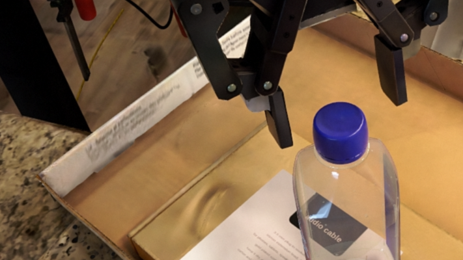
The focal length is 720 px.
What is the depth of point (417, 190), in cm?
60.6
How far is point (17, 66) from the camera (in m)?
1.083
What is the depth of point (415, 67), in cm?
69.1
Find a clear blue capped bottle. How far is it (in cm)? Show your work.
Location: (344, 254)
Opposite edges: (298, 219), (399, 217)
Size in pixels = sqrt((399 - 298)^2 + (219 - 217)^2) = 101 px
Actual size: about 5.9 cm
Depth = focal length * actual size / size in pixels = 720 * 5.9 / 101 = 42.1 cm
